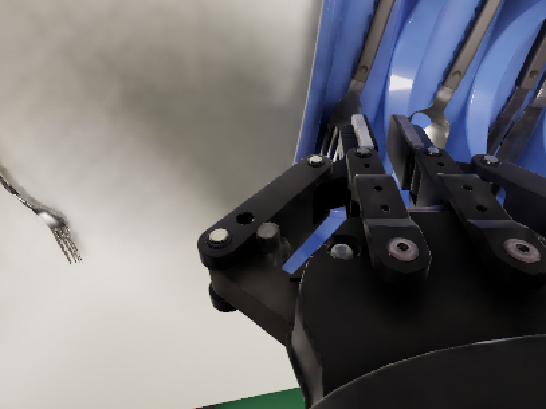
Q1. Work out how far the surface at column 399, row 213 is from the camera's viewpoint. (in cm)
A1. 8.4 centimetres or so.

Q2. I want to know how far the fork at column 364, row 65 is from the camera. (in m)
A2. It's 0.221 metres away.

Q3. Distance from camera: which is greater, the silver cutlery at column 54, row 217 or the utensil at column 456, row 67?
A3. The farther one is the silver cutlery.

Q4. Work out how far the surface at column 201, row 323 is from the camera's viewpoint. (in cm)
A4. 46.0 centimetres or so.

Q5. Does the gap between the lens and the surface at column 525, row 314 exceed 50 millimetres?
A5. yes

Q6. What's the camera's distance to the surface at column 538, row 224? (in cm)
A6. The camera is 9.6 centimetres from the surface at column 538, row 224.

